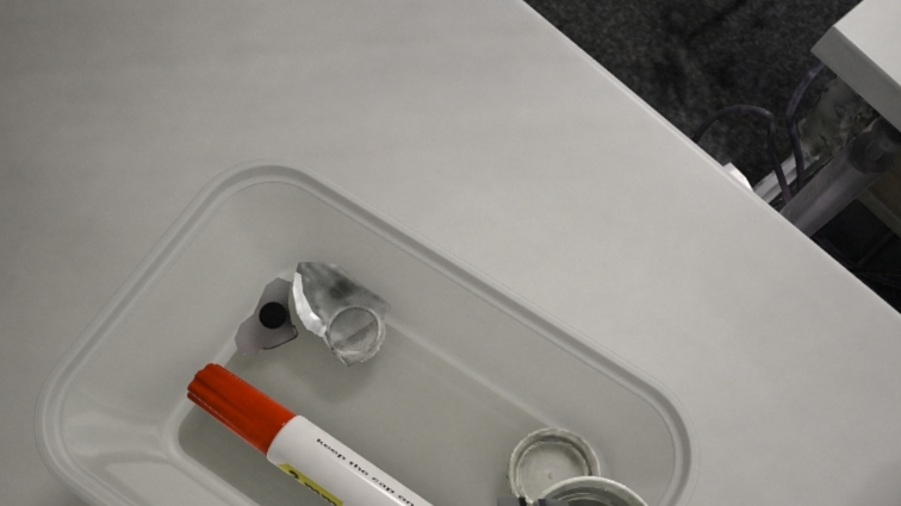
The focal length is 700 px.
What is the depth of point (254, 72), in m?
0.287
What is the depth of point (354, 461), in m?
0.230
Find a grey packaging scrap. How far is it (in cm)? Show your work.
Location: (330, 306)
Opposite edges: (296, 270), (381, 346)
Apparent size = √((381 − 296)² + (346 − 270)²) = 114 px
Actual size ≈ 4.2 cm
Depth = focal length × actual size ÷ apparent size = 700 × 4.2 ÷ 114 = 25.8 cm
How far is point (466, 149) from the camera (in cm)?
28.0
